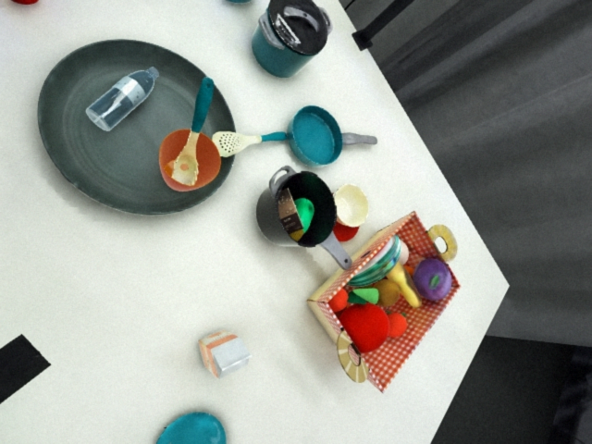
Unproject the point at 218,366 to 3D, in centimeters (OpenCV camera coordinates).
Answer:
(-9.7, 18.1, 41.5)

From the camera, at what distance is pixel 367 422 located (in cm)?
60.9

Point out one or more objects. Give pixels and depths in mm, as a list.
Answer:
- teal pan (310,137): 636 mm
- round purple plush toy (430,279): 582 mm
- clear plastic bottle (126,88): 446 mm
- black pot (275,233): 508 mm
- large round red plush (360,320): 509 mm
- cream bowl (355,215): 645 mm

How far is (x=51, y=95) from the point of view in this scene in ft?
1.386

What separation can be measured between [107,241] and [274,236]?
0.757ft

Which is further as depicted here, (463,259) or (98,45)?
(463,259)

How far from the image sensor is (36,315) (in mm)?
399

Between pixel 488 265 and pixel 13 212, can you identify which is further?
pixel 488 265

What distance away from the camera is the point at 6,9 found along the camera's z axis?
0.429 meters

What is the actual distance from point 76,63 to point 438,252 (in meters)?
0.647

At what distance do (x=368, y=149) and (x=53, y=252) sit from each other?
0.581m

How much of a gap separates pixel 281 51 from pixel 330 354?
0.529m

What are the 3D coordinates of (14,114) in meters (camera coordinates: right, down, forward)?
(-0.354, -0.135, 0.417)

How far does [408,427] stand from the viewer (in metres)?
0.654

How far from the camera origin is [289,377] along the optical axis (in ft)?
1.795

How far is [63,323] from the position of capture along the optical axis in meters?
0.410

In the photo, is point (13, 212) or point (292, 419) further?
point (292, 419)

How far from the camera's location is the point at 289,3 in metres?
0.541
